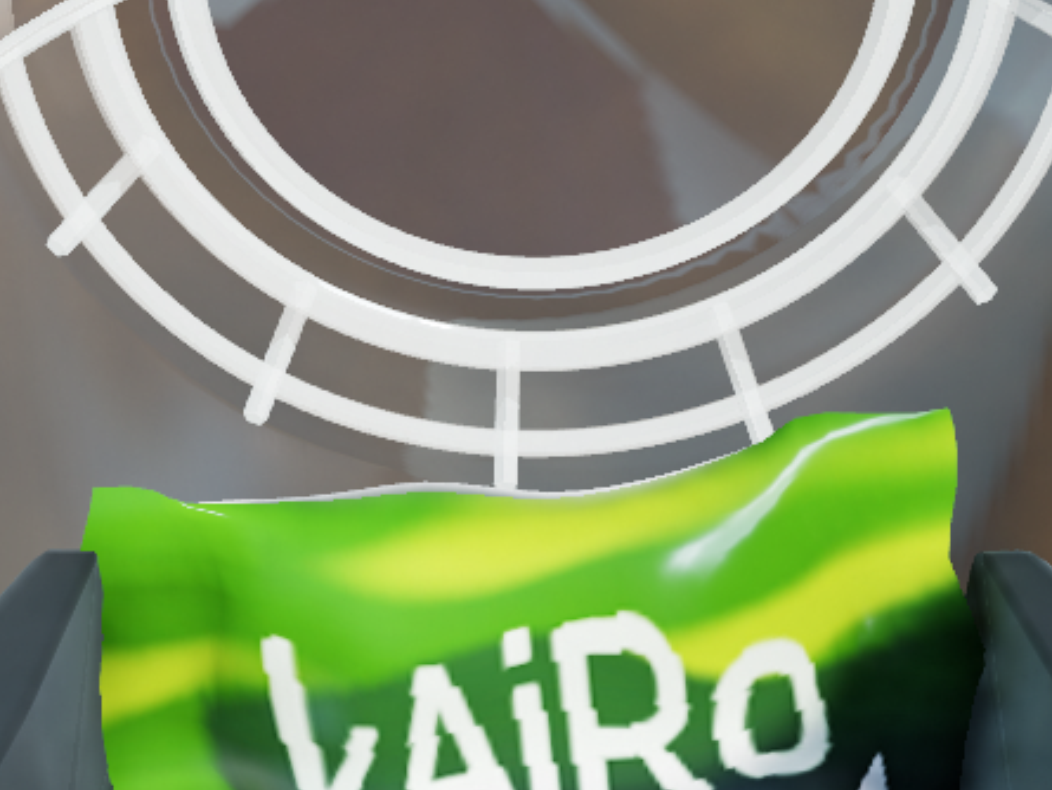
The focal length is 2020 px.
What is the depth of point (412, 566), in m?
0.10
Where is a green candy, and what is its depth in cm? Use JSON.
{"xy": [273, 729], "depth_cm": 10.0}
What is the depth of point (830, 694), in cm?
10.0
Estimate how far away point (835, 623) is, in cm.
10.0
